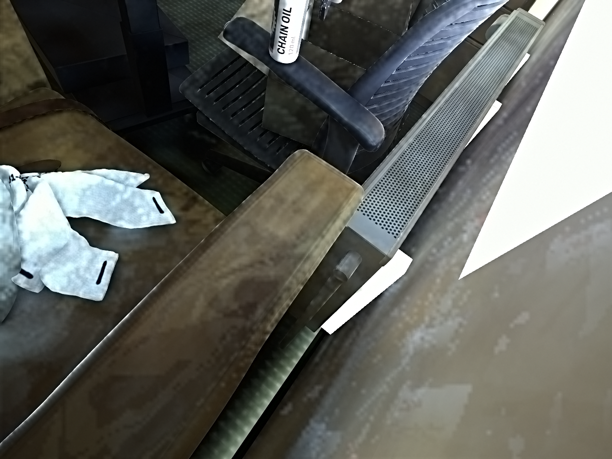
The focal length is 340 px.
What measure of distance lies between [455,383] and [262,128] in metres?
0.672

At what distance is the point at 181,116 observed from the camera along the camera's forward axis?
1312mm

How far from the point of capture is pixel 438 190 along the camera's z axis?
796mm

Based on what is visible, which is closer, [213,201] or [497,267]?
[497,267]

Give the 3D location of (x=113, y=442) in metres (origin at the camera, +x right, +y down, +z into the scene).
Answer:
(-0.135, 0.150, 0.241)

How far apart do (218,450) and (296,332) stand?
343mm

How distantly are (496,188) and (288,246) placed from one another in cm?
22.9

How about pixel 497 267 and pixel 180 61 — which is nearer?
pixel 497 267

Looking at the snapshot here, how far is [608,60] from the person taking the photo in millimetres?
577

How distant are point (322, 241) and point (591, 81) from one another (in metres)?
0.503

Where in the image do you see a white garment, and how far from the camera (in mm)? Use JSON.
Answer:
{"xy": [58, 267], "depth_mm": 479}

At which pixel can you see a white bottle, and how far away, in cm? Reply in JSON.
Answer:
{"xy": [287, 38], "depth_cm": 41.3}

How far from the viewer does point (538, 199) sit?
356 millimetres

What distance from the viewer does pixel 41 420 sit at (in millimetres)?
240

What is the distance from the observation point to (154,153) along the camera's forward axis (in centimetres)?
119.8

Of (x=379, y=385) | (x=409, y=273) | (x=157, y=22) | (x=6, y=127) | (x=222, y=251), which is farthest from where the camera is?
(x=157, y=22)

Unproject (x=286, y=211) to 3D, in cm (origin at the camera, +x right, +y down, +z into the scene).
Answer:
(-2.2, -2.0, 38.0)

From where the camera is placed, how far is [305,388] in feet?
1.998

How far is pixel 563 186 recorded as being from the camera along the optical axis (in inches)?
14.87
